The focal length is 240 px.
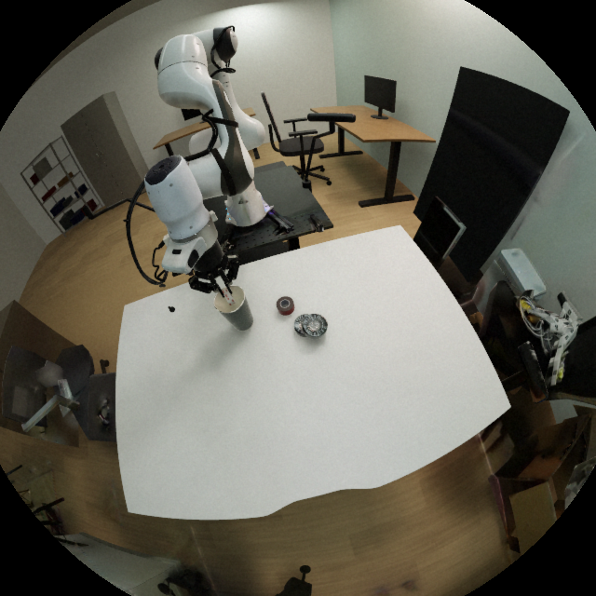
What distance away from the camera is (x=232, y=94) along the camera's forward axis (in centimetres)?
48.8

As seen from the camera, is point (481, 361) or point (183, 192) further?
point (481, 361)

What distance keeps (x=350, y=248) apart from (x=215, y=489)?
0.877 meters

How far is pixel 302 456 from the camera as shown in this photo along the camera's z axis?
1.572 ft

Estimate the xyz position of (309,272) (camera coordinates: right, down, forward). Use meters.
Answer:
(0.039, -0.086, 0.786)

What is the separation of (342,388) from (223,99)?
2.300ft

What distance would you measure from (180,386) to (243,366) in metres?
0.211

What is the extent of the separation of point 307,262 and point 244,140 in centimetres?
46.2

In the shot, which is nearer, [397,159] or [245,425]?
[245,425]

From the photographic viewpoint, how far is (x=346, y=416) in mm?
524

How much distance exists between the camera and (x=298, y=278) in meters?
0.776

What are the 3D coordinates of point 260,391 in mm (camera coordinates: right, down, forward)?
(-100, 247, 583)

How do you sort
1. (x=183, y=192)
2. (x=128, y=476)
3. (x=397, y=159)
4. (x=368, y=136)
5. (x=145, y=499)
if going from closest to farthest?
(x=183, y=192) < (x=145, y=499) < (x=128, y=476) < (x=368, y=136) < (x=397, y=159)

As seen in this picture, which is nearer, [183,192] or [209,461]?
[183,192]

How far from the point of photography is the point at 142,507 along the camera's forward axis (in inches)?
15.06

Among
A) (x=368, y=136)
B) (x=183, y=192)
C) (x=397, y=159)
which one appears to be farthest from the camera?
(x=397, y=159)

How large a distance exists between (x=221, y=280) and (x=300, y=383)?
45.7 cm

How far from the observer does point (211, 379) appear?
612 mm

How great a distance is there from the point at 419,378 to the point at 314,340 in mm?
314

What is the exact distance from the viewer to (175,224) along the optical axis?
13.72 inches

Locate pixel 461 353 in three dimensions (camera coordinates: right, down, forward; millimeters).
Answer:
(482, 163, 565)

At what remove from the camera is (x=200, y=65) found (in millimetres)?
273

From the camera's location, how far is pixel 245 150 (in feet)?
1.228
